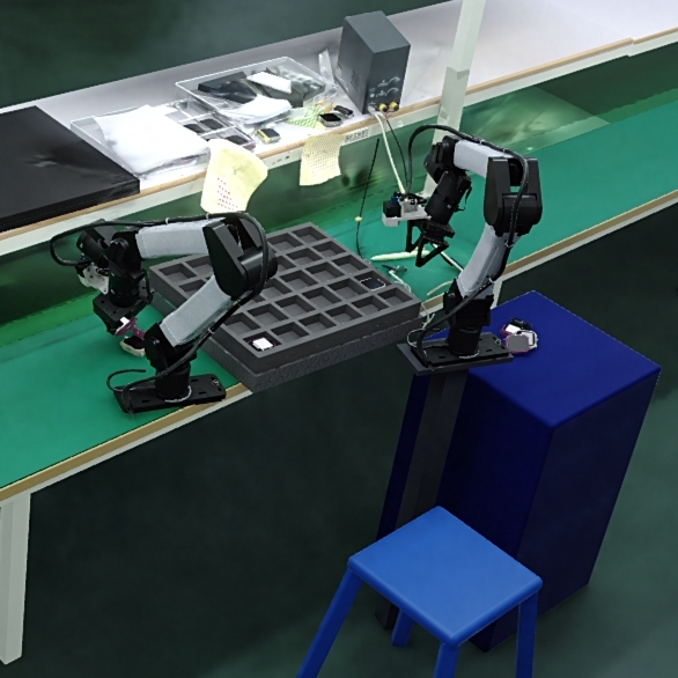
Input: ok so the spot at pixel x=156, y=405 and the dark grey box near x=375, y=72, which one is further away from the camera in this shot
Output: dark grey box near x=375, y=72
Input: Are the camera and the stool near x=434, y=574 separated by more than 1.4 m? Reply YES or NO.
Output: YES
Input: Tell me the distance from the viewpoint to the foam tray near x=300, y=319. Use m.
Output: 2.81
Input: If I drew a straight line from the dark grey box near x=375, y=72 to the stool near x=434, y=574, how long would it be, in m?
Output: 1.11
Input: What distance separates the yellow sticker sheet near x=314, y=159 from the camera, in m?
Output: 3.14
